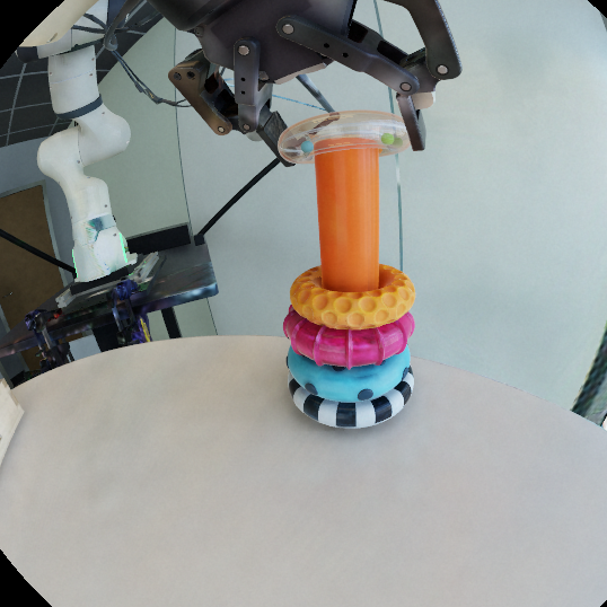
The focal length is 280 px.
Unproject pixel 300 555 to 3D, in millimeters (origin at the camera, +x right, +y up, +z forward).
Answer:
(-5, -136, 107)

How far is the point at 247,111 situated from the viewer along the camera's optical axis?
0.438 feet

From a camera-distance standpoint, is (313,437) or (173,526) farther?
(313,437)

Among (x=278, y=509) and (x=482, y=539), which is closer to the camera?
(x=482, y=539)

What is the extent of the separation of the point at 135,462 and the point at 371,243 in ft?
0.797

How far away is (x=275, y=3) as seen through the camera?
0.222ft

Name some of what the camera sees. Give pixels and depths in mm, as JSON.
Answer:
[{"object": "magenta ring", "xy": [357, 343], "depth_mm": 162}, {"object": "clear ring", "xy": [319, 130], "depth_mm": 117}, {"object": "orange ring", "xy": [361, 305], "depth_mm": 156}]

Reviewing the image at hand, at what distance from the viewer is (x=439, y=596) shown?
69 millimetres

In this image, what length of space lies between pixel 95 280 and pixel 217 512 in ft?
2.037

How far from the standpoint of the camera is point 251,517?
0.133m

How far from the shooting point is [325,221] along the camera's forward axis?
0.163 m

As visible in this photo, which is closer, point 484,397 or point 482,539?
point 482,539

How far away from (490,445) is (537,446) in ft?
0.131

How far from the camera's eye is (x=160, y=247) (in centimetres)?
114.2

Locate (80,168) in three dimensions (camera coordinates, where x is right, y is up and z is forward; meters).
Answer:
(-0.547, 0.325, 0.471)

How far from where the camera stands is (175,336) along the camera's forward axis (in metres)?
1.512

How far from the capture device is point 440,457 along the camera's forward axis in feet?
0.497

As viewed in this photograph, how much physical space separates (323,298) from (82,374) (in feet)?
1.190
